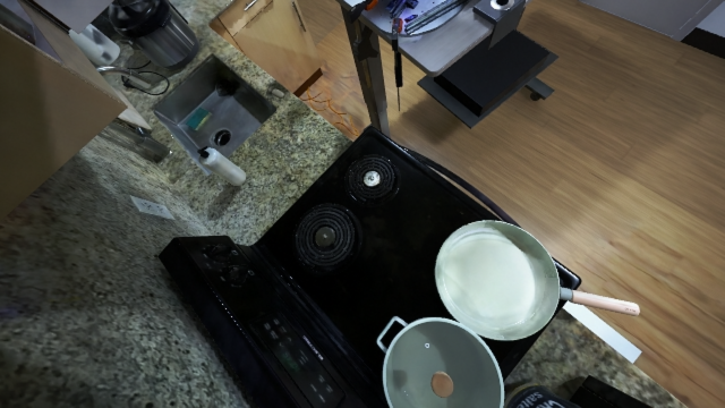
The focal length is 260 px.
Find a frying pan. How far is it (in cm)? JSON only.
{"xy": [487, 282], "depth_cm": 68.6}
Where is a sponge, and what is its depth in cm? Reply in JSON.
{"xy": [196, 119], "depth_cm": 129.4}
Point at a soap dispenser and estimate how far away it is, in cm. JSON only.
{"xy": [224, 168], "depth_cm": 88.7}
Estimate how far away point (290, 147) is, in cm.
100.9
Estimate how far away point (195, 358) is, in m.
0.48
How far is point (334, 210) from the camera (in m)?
0.83
